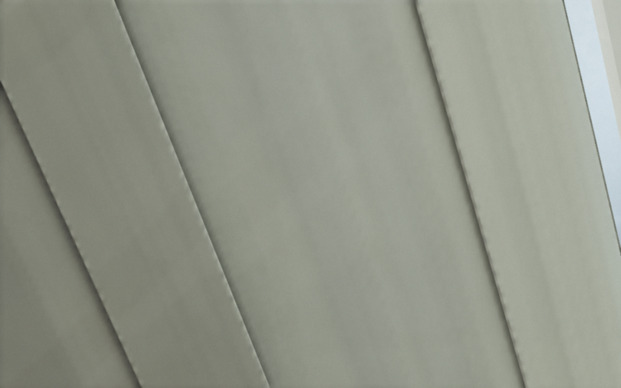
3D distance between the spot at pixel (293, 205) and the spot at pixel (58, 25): 22.7 cm.
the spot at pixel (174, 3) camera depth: 47.2 cm.
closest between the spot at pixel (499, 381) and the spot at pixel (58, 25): The spot at pixel (58, 25).
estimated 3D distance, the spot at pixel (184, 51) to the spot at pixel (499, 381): 40.3 cm.
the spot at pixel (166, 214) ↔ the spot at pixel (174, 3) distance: 16.5 cm.
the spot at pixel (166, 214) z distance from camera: 50.0 cm.
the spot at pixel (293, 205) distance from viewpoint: 51.5 cm.
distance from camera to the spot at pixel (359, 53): 49.3 cm.
